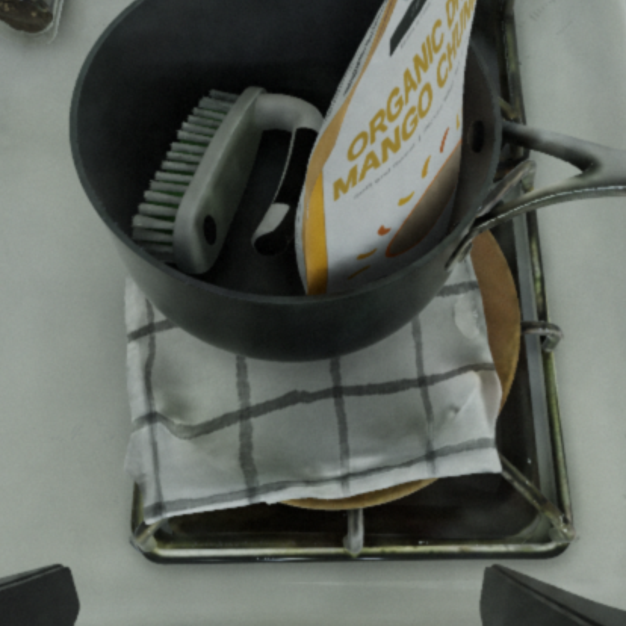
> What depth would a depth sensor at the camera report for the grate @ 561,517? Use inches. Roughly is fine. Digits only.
12
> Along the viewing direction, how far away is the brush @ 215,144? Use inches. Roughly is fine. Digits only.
12
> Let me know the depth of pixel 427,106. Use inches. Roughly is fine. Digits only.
8
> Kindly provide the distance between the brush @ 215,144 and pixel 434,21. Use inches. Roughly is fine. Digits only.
5
